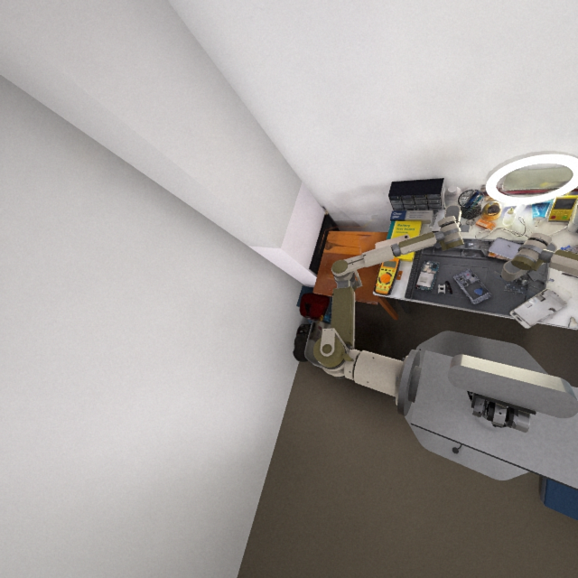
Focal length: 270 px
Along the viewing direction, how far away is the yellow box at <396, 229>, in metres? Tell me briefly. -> 1.339 metres.
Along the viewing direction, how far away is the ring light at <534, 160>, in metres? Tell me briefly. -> 0.912 metres.
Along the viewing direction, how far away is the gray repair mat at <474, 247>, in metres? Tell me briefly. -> 1.163 metres.
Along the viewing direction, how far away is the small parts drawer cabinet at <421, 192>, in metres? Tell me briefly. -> 1.202 metres.
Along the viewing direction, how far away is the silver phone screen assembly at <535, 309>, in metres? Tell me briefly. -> 0.995 metres.
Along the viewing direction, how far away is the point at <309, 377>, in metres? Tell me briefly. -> 2.197 metres.
